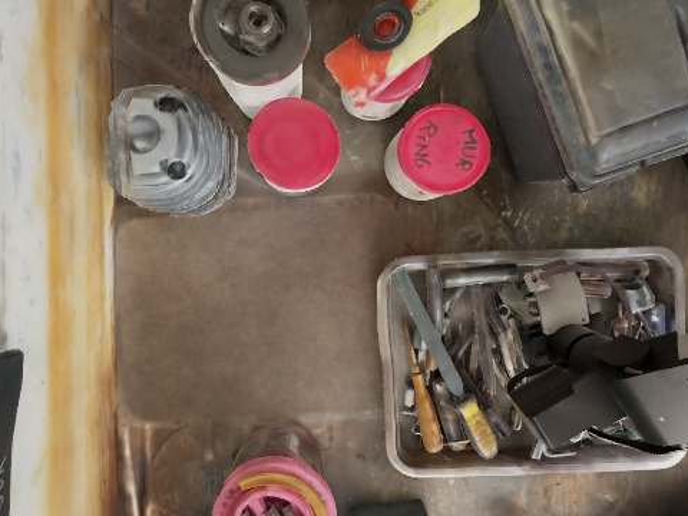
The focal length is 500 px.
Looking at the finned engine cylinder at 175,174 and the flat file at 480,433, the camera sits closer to the finned engine cylinder.
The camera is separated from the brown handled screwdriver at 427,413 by 0.675 meters.
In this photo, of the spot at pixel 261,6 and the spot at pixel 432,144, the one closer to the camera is the spot at pixel 261,6.
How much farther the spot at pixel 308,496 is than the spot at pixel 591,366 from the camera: 0.078 meters.
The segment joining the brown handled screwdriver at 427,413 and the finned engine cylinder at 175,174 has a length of 0.440 meters.
